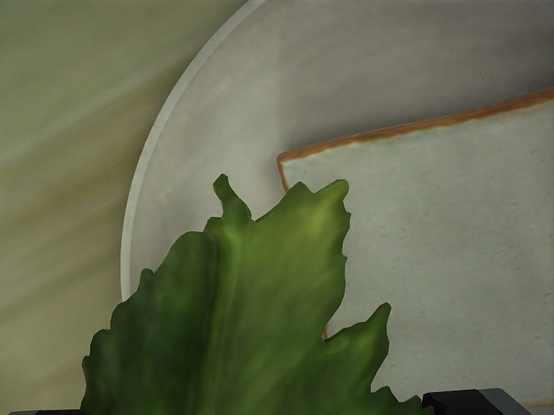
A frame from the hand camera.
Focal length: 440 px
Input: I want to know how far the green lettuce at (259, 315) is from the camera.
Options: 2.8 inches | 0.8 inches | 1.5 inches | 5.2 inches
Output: 2.8 inches
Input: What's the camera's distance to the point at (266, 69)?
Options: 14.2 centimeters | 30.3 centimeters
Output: 14.2 centimeters
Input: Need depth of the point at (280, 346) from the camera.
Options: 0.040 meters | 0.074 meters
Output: 0.074 meters
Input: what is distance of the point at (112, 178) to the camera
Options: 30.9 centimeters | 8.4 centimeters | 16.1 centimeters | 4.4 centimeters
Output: 16.1 centimeters
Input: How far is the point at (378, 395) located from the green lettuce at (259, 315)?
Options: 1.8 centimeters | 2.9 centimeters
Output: 2.9 centimeters
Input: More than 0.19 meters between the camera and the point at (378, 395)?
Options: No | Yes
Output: No
